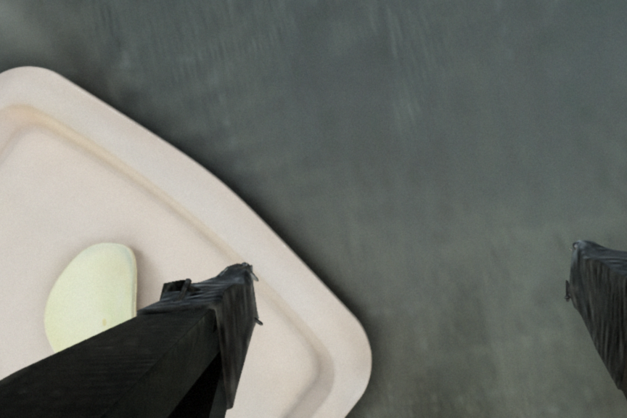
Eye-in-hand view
Operator: pointing at the surface at <215, 85>: required horizontal and vertical move
[centimetres] Write numbers in words.
Robot: left: five centimetres, up: one centimetre
Operator: in the cam frame, jaws up or down toward the surface at <271, 308>
Robot: down
Operator: Side offset from my fingertips to the surface at <27, 332>? [centimetres] Write numbers in words.
Robot: left: twelve centimetres
Operator: The surface at <27, 332> — how far ahead of the fingertips along the approach axis? [centimetres] Write numbers in words.
Robot: five centimetres
Operator: On which side, left or right, of the fingers is the surface at <271, 308>?
Robot: left
Operator: gripper pushed 3 centimetres where it points... still short of the surface at <271, 308>? Write 1 for yes and 0 for no.
Robot: 1
Operator: Up or down in my own frame, to aim at the surface at <27, 332>?
Robot: down
